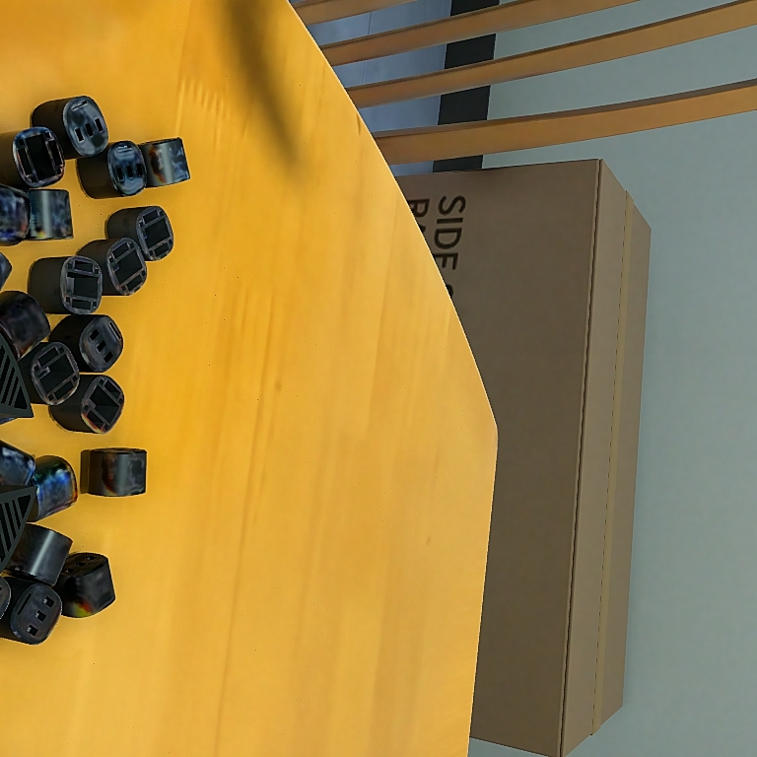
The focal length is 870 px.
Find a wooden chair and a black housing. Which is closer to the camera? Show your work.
Wooden chair: pixel (468, 143), depth ≈ 93.7 cm
Black housing: pixel (109, 467), depth ≈ 25.2 cm
Depths: 25.2 < 93.7
Closer to the camera: black housing
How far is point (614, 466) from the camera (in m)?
1.61
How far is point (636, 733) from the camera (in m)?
1.74
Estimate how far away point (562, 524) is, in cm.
141.6
